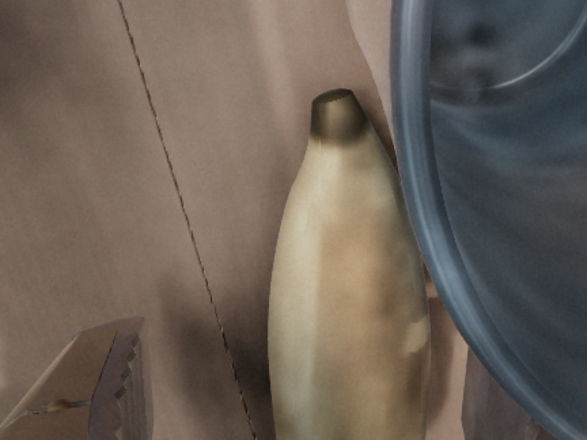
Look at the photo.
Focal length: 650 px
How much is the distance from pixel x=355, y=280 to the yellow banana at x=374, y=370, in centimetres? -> 1.8
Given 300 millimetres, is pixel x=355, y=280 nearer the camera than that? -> yes
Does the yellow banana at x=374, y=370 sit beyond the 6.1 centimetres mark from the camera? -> yes
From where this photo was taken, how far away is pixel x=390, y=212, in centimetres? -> 12.2
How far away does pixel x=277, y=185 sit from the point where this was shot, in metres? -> 0.144
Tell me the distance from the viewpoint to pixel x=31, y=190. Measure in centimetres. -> 14.0
